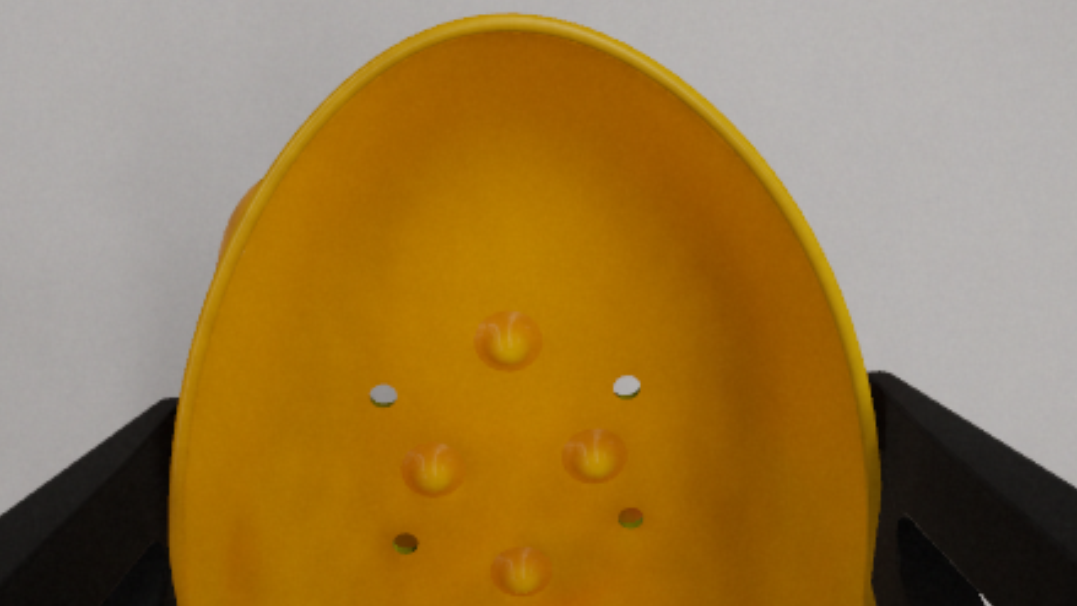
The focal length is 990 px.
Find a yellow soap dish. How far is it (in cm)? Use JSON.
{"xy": [352, 526], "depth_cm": 13.7}
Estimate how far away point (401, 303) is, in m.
0.127
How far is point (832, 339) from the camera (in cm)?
9.5
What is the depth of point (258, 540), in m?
0.122
